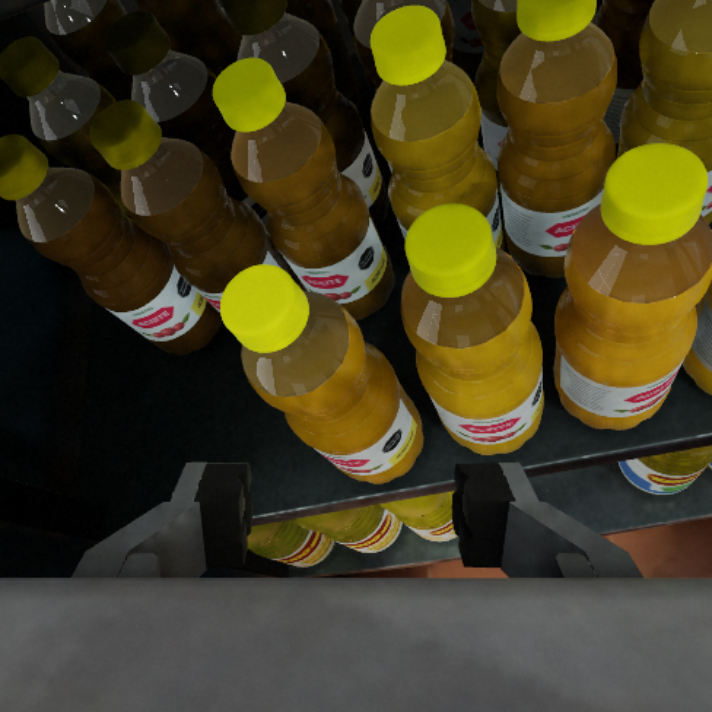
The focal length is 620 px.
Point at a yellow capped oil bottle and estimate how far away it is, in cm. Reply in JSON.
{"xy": [474, 336], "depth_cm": 24.3}
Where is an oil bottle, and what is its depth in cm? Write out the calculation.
Position in the image: (330, 237)
Opposite edges: (271, 240), (360, 190)
Apparent size = √((360 - 271)² + (240 - 190)²) = 102 px
Physical size ≈ 6.1 cm
Depth = focal length · physical size / apparent size = 620 · 6.1 / 102 = 37.1 cm
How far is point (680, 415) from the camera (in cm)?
35.8
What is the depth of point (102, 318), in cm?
52.1
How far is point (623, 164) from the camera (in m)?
0.21
